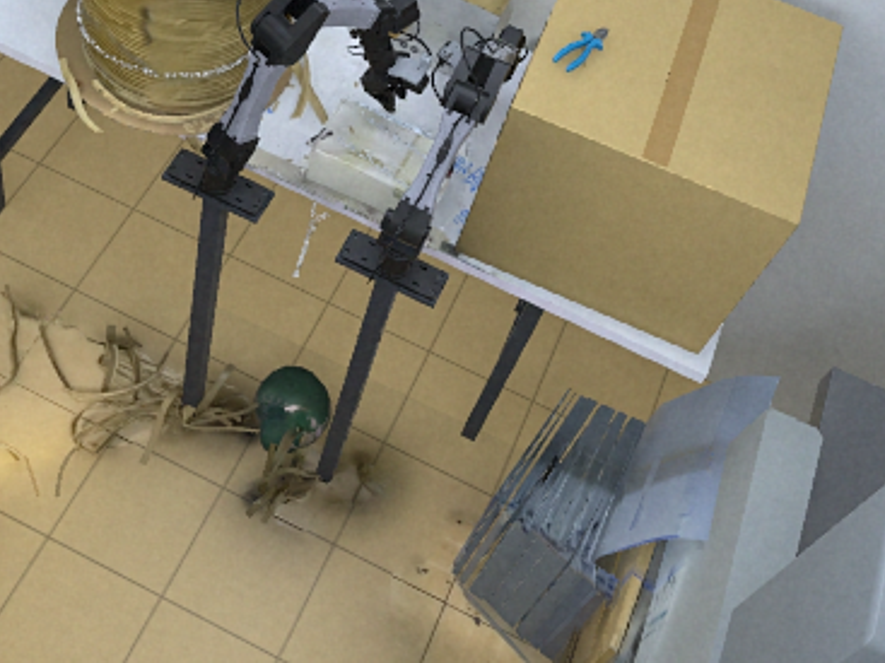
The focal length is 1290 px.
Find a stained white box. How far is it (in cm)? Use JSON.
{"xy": [326, 150], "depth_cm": 260.5}
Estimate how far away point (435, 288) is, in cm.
245.5
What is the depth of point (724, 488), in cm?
254.7
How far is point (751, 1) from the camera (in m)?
2.506
